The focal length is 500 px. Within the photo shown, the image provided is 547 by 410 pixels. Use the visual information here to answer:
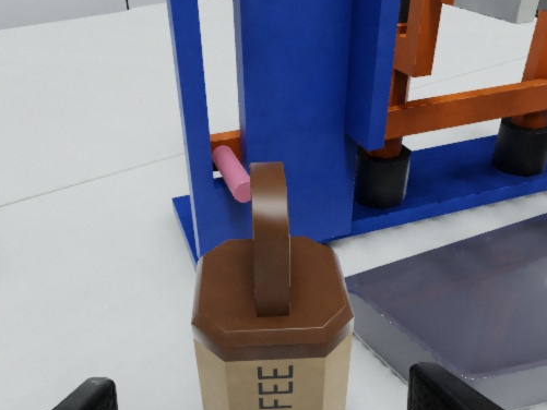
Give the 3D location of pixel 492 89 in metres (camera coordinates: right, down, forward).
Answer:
(0.118, -0.062, 0.276)

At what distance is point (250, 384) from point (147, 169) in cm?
25.7

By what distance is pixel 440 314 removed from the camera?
22.3 cm

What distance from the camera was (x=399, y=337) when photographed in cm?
19.2

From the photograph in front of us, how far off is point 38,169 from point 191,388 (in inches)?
9.15

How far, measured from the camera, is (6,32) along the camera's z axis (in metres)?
0.723

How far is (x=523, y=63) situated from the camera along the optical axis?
539mm

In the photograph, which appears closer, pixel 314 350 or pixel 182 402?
pixel 314 350

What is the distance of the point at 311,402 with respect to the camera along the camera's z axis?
0.128 m

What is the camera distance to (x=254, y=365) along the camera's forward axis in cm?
12.0

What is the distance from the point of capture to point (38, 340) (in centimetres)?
22.1

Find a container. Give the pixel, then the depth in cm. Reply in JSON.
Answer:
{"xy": [261, 372], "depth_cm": 12.1}

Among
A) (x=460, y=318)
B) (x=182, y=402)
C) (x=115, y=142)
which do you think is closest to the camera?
(x=182, y=402)

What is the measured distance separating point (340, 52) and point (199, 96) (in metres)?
0.063

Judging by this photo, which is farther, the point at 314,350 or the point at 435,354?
the point at 435,354

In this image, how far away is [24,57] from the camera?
0.608m

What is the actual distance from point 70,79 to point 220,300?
483 mm

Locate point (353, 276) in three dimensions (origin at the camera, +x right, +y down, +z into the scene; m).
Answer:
(0.039, 0.036, 0.252)
